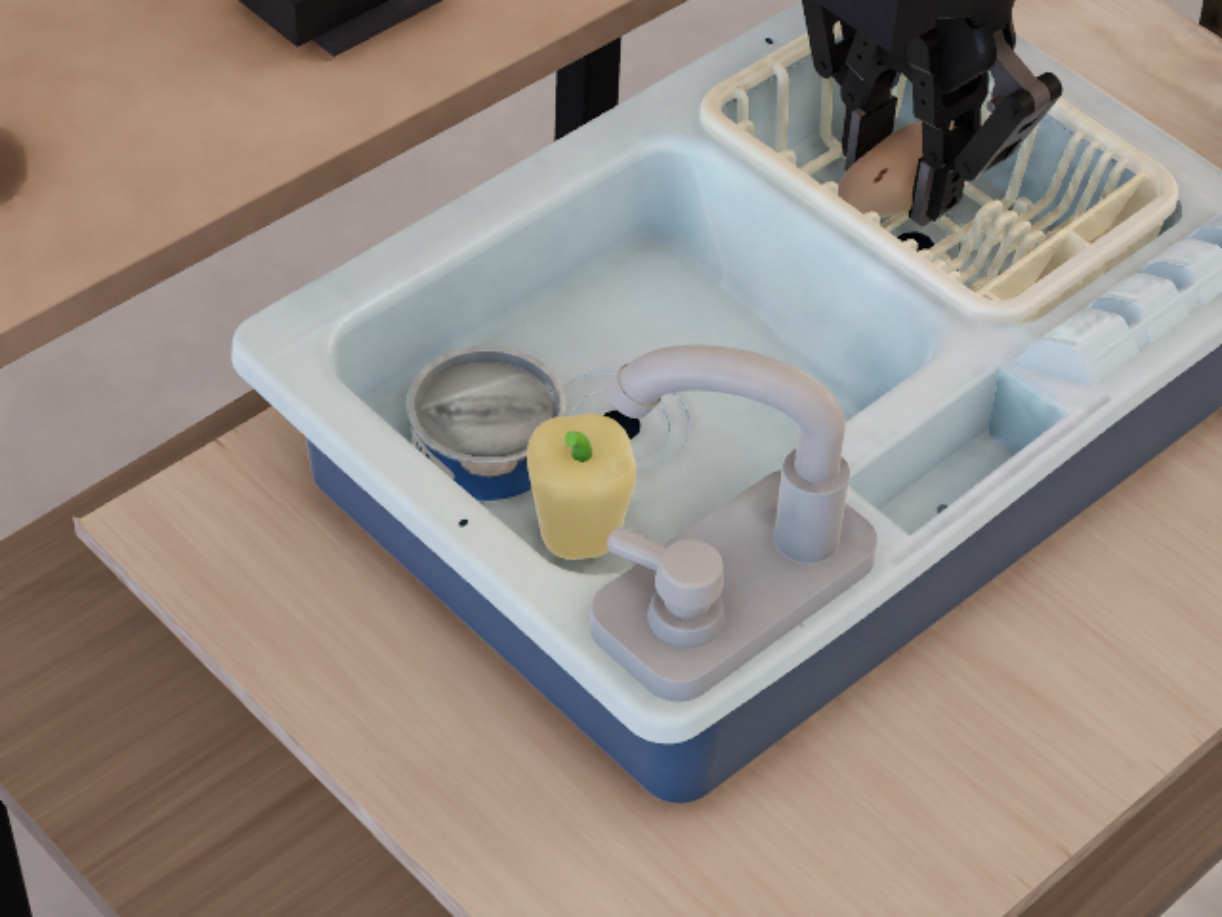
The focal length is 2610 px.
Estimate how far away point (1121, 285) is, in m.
1.061
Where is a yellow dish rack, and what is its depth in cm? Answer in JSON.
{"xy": [1056, 258], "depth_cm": 111.4}
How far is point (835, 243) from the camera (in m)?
1.100
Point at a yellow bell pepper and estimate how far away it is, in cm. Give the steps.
Position in the image: (596, 501)
Opposite edges: (575, 416), (593, 557)
Size in the image = √((593 − 575)² + (557 − 416)²) = 142 px
Actual size ≈ 5.8 cm
Depth = focal length × actual size / size in the image = 2610 × 5.8 / 142 = 106.6 cm
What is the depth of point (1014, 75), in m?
1.066
